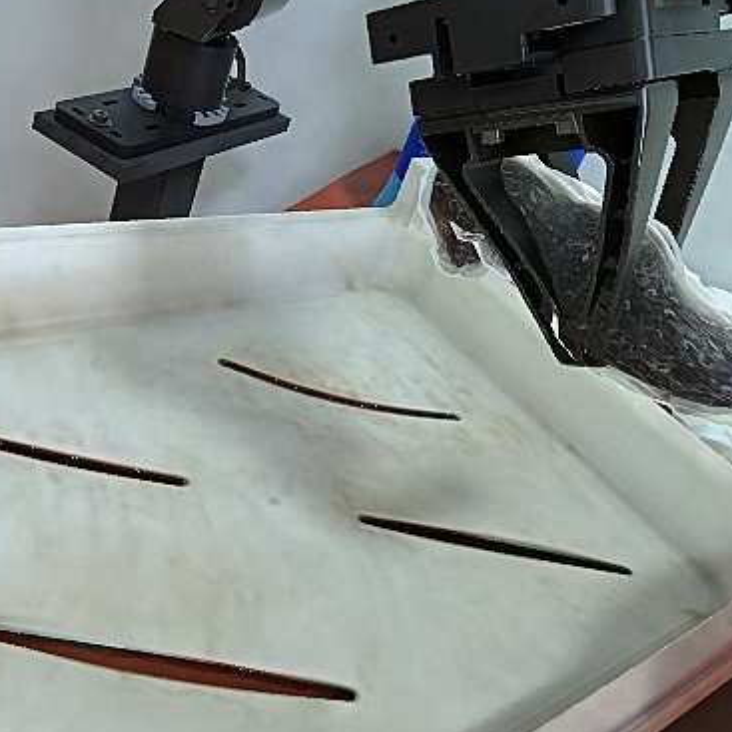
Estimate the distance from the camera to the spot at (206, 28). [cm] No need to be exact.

60 cm

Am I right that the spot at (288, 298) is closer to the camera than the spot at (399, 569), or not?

No

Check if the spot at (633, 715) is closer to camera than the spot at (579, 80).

No

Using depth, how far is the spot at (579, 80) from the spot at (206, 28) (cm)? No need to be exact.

45 cm

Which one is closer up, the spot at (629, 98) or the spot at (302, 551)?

The spot at (629, 98)

